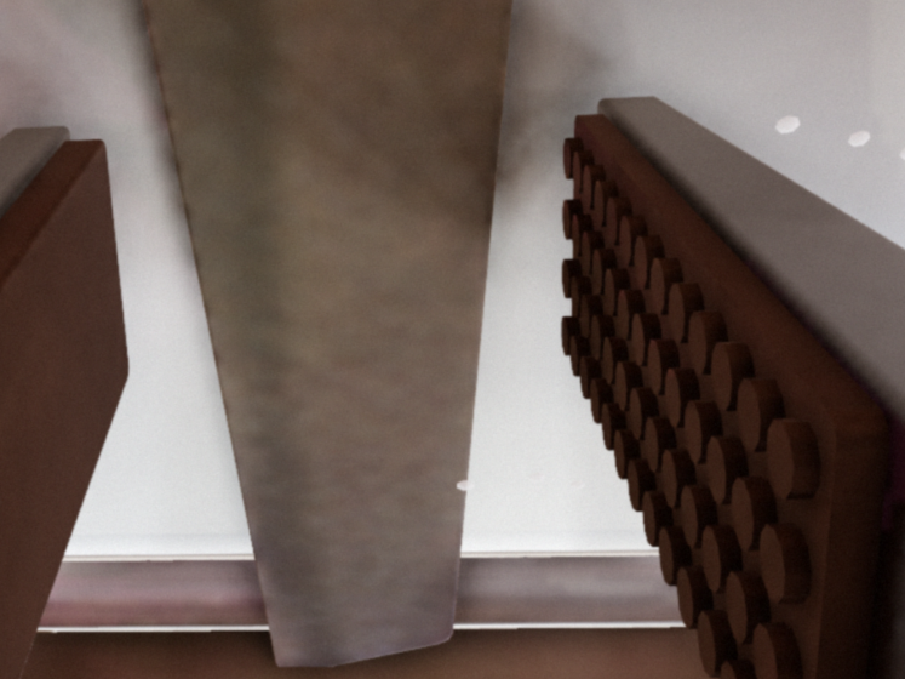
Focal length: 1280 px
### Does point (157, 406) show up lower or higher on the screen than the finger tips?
lower

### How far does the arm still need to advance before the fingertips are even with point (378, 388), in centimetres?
2.0

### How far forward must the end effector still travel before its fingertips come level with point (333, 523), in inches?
1.2

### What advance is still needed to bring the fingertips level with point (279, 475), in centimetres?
2.7

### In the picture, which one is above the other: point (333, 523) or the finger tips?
the finger tips

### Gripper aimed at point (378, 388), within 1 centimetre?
no

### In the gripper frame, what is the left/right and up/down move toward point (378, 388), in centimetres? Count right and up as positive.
0.4, -2.1

